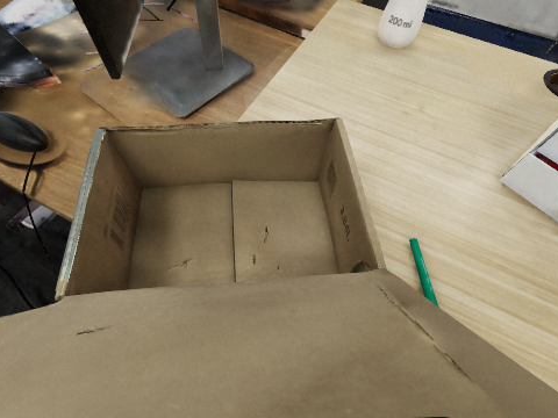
How far do you reckon the computer mouse at (2, 123) is from the white container at (393, 29)?
66.0 centimeters

How far do you reckon the surface at (498, 339) is from the surface at (355, 27)?
55.6 centimeters

How far do you reckon the computer monitor at (169, 64) is from the surface at (4, 231)?
109.2 centimeters

